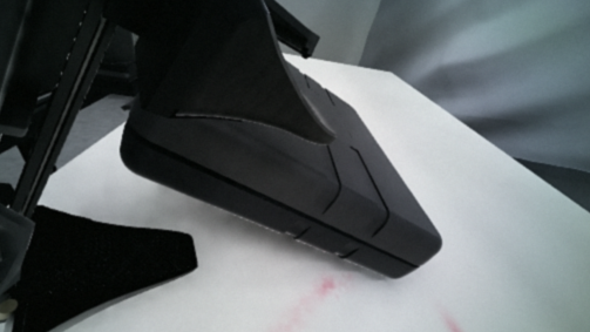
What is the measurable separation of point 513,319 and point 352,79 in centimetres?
70.8

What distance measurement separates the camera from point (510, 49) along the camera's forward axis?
71.0 centimetres

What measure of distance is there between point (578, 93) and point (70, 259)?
875 mm

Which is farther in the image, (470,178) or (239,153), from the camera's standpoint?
(470,178)

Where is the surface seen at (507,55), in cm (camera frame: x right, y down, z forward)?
(63.1, -33.0, 71.9)

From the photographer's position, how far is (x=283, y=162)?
124 millimetres

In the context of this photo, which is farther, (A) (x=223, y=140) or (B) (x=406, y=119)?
(B) (x=406, y=119)

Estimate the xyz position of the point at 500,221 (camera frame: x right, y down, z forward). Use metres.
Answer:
(0.242, 0.064, 0.292)

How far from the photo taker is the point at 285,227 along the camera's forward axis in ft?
0.483

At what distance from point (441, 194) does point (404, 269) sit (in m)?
0.183

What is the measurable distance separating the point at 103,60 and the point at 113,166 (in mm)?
294

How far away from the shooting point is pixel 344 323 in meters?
0.169

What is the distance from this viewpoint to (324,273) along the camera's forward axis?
0.196m

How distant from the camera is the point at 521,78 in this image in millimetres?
679

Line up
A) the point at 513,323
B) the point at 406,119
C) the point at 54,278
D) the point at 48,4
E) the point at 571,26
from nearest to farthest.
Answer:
the point at 48,4 → the point at 54,278 → the point at 513,323 → the point at 406,119 → the point at 571,26

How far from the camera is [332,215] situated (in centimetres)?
14.3

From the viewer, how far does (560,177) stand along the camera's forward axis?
61.1 cm

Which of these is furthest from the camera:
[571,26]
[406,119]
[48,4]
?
[571,26]

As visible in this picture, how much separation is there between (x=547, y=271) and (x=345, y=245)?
0.228 meters

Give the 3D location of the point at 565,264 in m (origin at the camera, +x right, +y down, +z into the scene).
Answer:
(0.272, 0.099, 0.252)

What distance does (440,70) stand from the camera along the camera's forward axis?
3.170 feet

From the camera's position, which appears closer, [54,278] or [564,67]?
[54,278]

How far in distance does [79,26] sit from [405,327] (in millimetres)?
222
